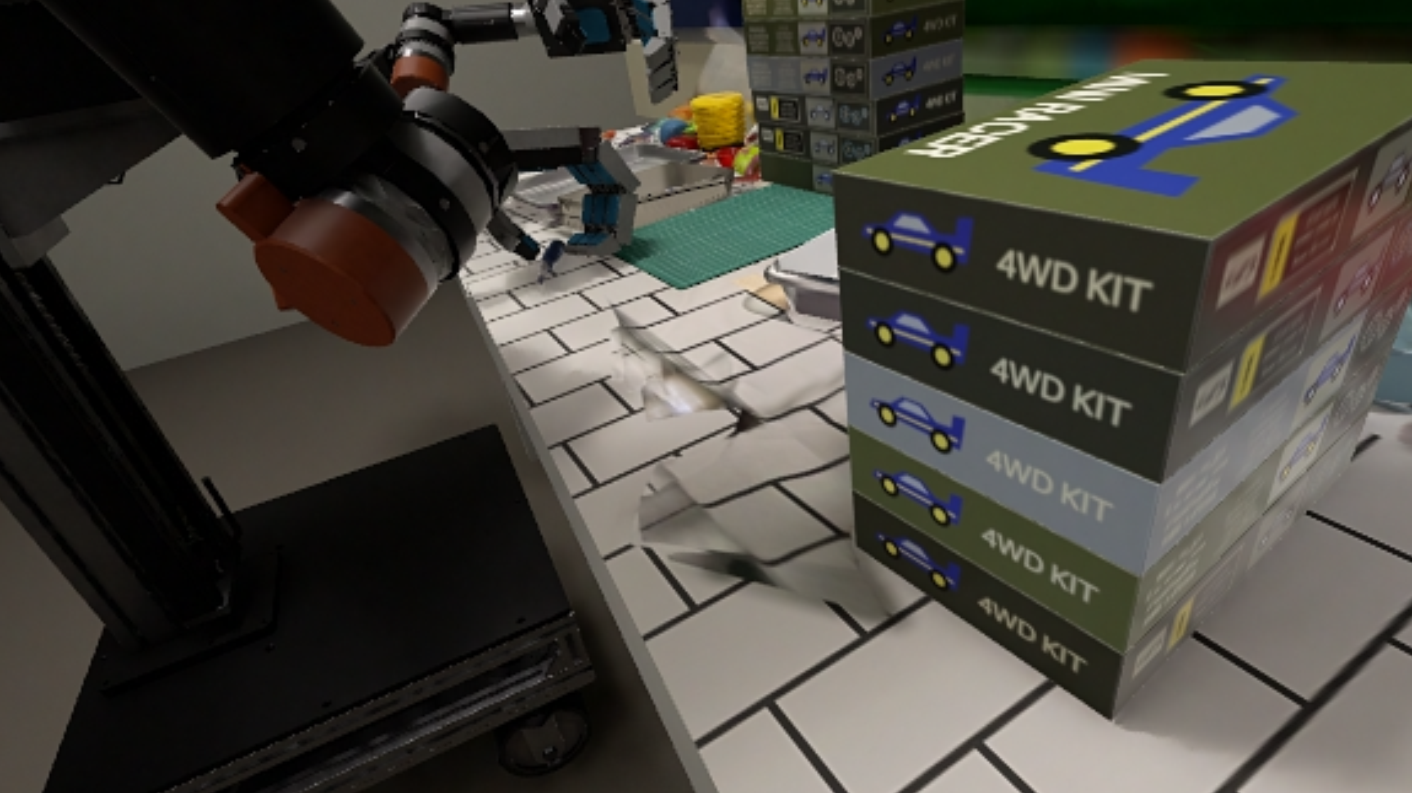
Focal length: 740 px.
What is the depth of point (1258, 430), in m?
0.275
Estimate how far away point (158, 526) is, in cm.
83.1
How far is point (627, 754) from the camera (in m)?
1.133
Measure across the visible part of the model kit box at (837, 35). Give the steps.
Actual size: about 26.5 cm
Edge pixels: (746, 45), (964, 23)
Size in the image = sqrt((964 - 746)^2 + (45 - 23)^2) = 219 px
